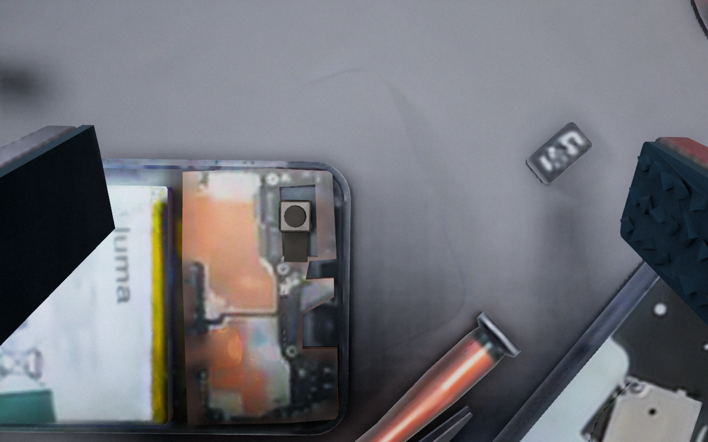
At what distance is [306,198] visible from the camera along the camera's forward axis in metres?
0.138

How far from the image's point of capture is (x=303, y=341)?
140mm

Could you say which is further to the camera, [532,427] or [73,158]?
[532,427]

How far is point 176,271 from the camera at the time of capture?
0.139 metres

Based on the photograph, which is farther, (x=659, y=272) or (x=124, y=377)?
(x=124, y=377)

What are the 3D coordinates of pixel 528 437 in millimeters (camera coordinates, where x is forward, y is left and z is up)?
(143, -48, -60)

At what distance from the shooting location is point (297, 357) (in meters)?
0.137

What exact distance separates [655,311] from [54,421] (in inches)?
6.46

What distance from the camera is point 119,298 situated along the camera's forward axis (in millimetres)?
135

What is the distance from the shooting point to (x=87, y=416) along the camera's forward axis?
0.447 ft

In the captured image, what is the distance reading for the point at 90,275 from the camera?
0.134 m

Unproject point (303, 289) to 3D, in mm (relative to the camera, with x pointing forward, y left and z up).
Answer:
(136, 13, -18)

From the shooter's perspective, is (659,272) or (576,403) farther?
(576,403)

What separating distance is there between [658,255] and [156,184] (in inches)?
4.57

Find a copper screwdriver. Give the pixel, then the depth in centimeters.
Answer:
(448, 368), 13.4 centimeters

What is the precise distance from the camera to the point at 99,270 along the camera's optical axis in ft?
0.441

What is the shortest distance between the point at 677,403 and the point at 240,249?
0.122 m
